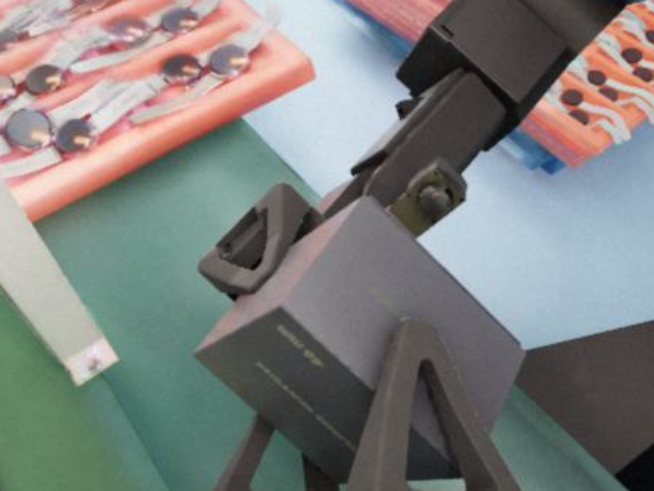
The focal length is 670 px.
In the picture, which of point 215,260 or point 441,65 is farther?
point 441,65

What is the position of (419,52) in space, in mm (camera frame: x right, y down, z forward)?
(75, -156, 537)

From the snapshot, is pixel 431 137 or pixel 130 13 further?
pixel 130 13

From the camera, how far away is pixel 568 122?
4.423 ft

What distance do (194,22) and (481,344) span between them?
2.095ft

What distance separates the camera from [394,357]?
23.2 centimetres

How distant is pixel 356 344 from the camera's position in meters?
0.237

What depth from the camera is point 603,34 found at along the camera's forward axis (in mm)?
1484

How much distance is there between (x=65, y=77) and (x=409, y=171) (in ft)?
1.476

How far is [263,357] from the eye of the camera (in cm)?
26.4

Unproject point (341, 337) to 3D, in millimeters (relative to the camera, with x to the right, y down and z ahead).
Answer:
(5, 32, 235)

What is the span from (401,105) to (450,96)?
1.63 inches

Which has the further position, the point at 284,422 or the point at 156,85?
the point at 156,85

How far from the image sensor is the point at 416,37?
1.597 meters

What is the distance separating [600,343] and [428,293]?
881mm

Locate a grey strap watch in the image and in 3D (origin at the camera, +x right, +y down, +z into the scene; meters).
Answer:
(230, 69), at (-0.108, -0.195, 0.737)

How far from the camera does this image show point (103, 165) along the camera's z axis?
2.161ft

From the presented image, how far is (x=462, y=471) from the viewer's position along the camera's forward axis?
0.233 metres
